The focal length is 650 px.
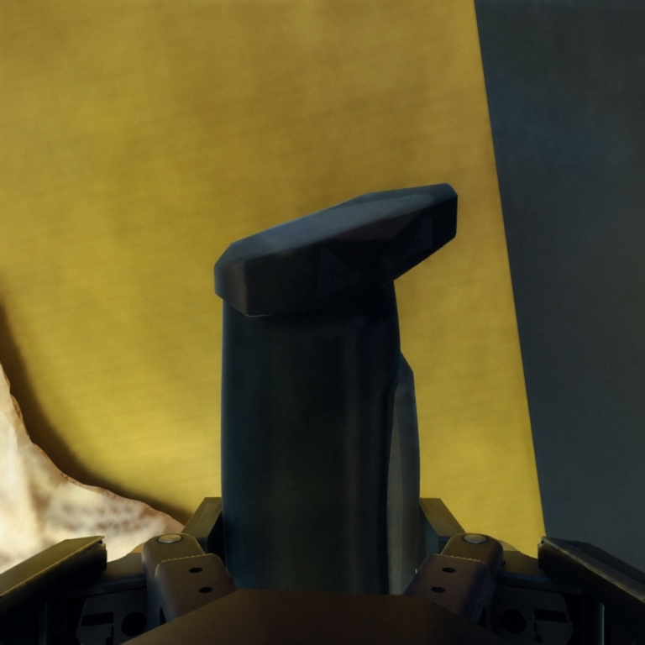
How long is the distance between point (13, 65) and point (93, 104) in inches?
1.21

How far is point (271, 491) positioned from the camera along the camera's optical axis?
157 mm

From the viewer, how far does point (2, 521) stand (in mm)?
265

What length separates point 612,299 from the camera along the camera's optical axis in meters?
1.08

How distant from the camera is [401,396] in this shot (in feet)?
0.52

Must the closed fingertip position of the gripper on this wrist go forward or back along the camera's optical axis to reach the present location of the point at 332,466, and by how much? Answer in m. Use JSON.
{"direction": "back", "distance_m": 0.036}

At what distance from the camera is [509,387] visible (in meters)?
0.27

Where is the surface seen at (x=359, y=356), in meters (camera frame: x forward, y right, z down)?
(0.148, 0.008, 0.008)

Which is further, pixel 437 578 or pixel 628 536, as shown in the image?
pixel 628 536

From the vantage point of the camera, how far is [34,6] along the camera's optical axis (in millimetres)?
227

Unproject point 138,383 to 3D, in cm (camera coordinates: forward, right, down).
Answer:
(27.5, -7.8, 2.6)

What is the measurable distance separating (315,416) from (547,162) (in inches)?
38.02

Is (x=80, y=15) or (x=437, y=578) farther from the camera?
(x=80, y=15)

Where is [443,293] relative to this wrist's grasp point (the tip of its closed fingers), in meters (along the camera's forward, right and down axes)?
(0.068, 0.048, -0.072)

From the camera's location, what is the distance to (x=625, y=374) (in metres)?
1.12

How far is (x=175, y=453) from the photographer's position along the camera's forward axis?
0.29 meters

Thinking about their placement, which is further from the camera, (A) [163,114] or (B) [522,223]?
(B) [522,223]

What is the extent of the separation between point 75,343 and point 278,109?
5.00 inches

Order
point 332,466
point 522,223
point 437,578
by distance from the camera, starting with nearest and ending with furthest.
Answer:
point 437,578
point 332,466
point 522,223

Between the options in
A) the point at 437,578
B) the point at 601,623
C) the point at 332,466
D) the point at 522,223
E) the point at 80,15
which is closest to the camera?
the point at 437,578

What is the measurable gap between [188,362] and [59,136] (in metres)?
0.10

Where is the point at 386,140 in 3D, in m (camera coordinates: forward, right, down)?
(0.239, 0.024, -0.067)

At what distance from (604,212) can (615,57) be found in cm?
23.0

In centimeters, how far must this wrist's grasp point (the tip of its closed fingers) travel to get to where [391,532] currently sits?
2.9

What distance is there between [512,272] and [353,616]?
1064mm

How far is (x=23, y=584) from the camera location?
117mm

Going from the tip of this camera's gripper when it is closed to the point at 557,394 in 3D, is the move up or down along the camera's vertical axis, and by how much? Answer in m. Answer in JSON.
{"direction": "down", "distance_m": 0.065}
